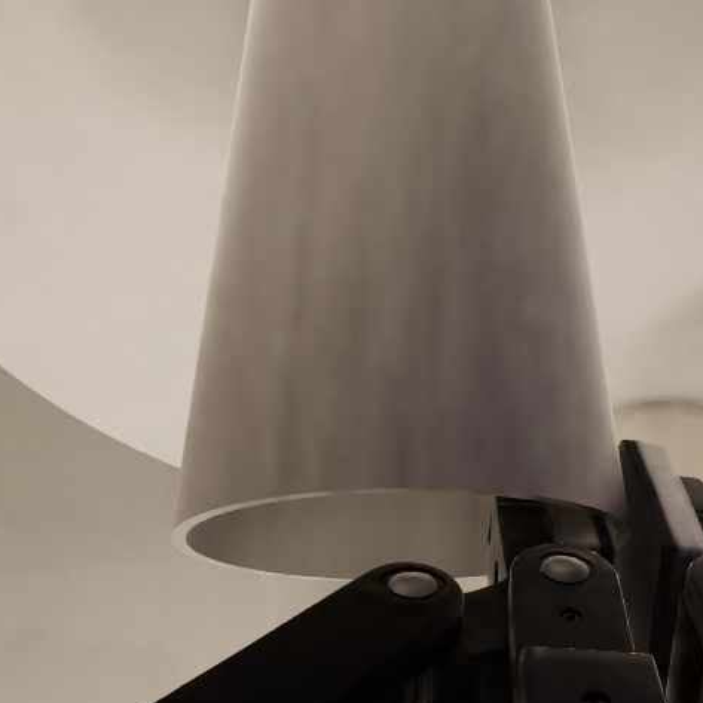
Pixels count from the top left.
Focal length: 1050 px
From where this photo was taken, how far away is the cup located at (407, 360)? I need it in millimetres.
Roughly 131 millimetres.

How far back is the point at (617, 125) relative to the point at (247, 339), as seen by the camera? I need it in millimetres.
Roughly 108 millimetres.

What's the additional depth of the point at (645, 352) compared with the point at (220, 489)? I need it in millimetres.
Roughly 252 millimetres.

